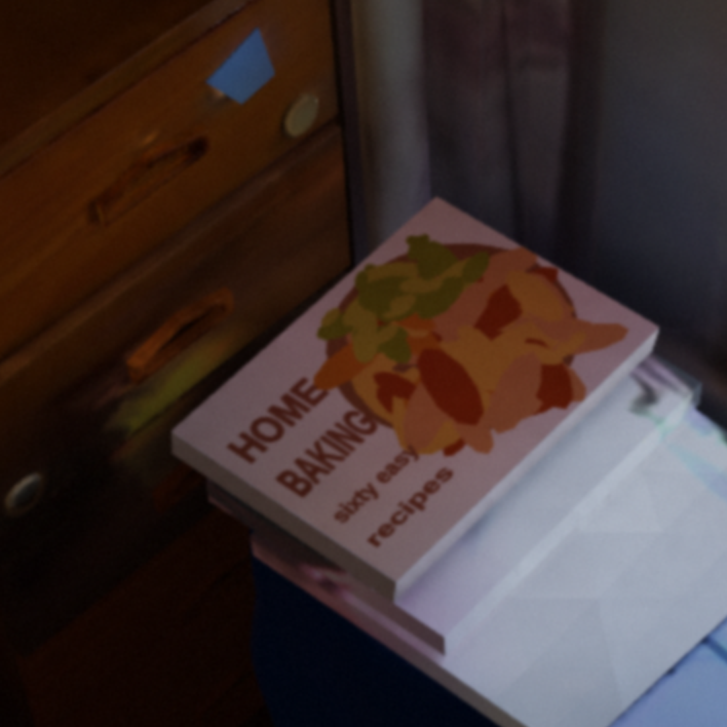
### For this image, determine the depth of pixel (431, 482). Answer in feet.
5.3 feet

### Does pixel (369, 536) fall at a range of less than 3.4 feet from the camera?
no

### Is pixel (460, 462) nearer than 2 feet to the camera or not?
no

### Give me the depth of the book near (525, 344). Answer in feet.
5.5 feet

### Depth-wise, which is further back, pixel (460, 457) or pixel (673, 710)?
pixel (460, 457)

### Would pixel (299, 349) be more than 10 feet from the camera in this shot?
no

